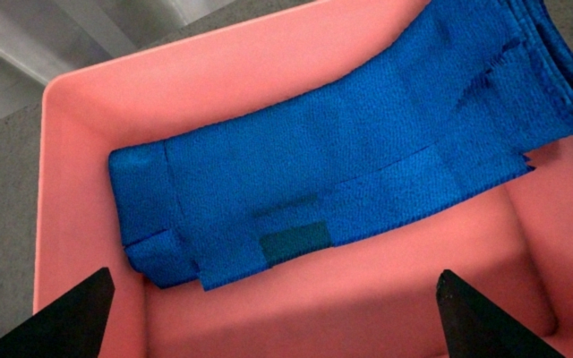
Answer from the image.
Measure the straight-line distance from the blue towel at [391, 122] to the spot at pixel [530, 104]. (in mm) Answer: Roughly 95 millimeters
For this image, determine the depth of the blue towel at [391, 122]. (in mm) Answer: Roughly 282 millimeters
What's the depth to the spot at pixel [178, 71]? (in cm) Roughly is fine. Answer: Roughly 29 centimeters
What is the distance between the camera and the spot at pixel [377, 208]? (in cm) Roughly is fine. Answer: Roughly 28 centimeters
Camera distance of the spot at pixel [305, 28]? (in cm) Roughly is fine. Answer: Roughly 27 centimeters
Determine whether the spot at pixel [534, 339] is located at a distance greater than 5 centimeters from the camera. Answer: Yes
